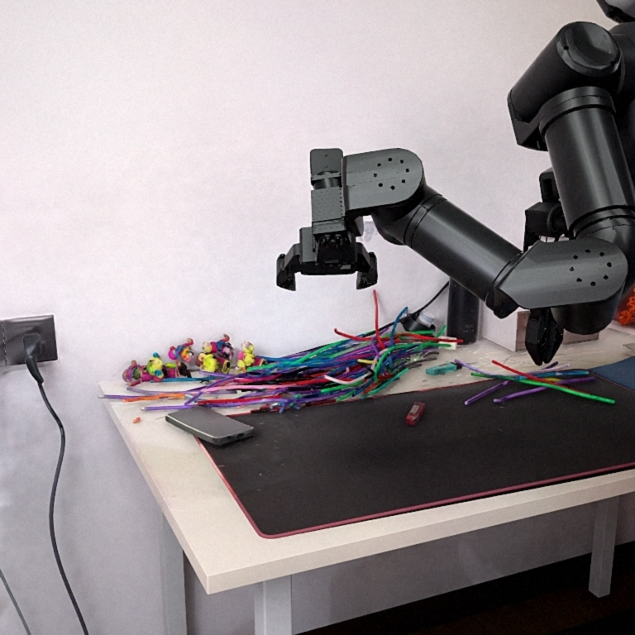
est. distance the pipe cleaners @ x=355, y=382 to the dark grey slab @ x=203, y=418 = 1.0 ft
est. distance the wall socket @ x=26, y=344 to pixel x=319, y=364 = 1.7 ft
est. distance pixel x=173, y=572 to pixel x=298, y=416 = 1.6 ft
est. distance pixel x=213, y=452 to pixel x=404, y=409 = 1.2 ft
est. distance pixel x=532, y=233 to pixel x=600, y=627 = 2.5 ft
the pipe cleaners @ x=355, y=382 camera range = 5.0 ft
lens-to-dark grey slab @ x=203, y=418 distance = 4.5 ft
sensor-to-wall socket @ x=26, y=344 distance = 4.9 ft
